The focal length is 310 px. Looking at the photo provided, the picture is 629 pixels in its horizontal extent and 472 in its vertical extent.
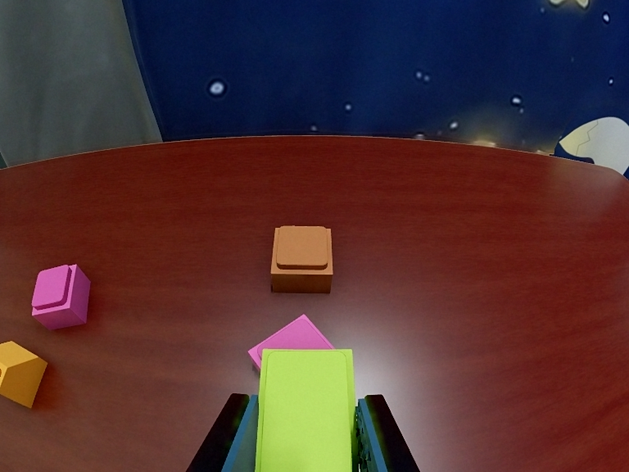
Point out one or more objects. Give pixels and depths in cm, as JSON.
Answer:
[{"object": "pink brick", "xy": [57, 301], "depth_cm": 13.2}, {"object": "brown brick", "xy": [311, 252], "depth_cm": 16.1}, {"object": "yellow sloped brick", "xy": [18, 381], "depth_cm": 10.2}]

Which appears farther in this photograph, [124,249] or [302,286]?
[124,249]

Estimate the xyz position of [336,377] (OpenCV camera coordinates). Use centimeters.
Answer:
(0.7, 4.5, 9.3)

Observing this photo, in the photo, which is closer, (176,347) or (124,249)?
(176,347)

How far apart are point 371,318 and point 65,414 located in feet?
0.588

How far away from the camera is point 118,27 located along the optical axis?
192 millimetres

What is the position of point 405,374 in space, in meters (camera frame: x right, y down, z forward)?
(0.045, 0.069, 0.142)

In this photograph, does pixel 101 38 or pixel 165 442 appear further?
pixel 101 38

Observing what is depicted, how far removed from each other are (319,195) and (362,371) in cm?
12.8

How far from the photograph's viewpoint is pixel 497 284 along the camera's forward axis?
6.97 inches

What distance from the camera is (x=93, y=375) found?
5.09 inches

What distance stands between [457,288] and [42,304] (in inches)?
9.69

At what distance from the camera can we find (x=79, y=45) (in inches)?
7.57

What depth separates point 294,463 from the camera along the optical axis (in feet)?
0.241

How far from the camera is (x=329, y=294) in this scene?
0.564ft

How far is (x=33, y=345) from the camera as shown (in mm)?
133

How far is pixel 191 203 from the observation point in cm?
21.8

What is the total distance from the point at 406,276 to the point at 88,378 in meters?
0.193
